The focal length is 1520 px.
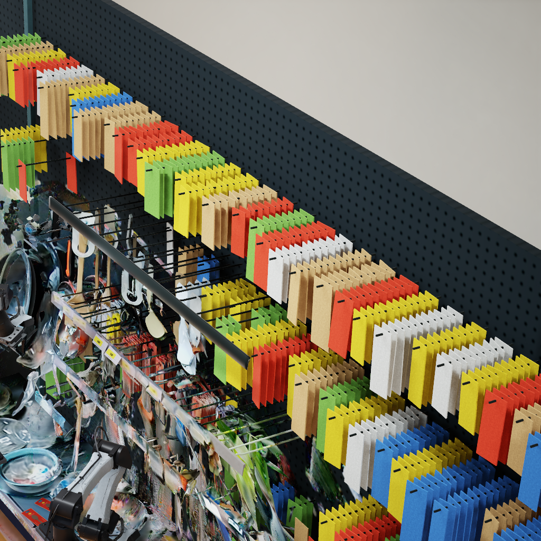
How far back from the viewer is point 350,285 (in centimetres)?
369.7

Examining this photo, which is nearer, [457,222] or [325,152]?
[457,222]

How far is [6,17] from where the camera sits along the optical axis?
535.4 centimetres

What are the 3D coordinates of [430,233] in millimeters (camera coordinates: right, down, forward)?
(385, -88, 3665)

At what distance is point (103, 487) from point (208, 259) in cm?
80.5

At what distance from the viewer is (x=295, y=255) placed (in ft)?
12.436

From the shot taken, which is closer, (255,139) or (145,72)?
(255,139)

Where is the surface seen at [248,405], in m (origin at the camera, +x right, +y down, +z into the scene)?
(-0.065, 0.392, 4.423)

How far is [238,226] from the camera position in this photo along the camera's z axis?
402.3cm

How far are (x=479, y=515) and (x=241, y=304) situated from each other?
3.372 feet

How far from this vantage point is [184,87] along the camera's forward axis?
4457 mm

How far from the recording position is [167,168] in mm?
4223

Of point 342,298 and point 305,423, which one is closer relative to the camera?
point 342,298

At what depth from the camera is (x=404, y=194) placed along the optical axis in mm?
3711

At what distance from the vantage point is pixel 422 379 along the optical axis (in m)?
3.472

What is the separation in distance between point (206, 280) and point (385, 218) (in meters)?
0.853

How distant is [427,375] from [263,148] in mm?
980

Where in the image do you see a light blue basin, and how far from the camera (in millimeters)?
[27,464], 5520 millimeters
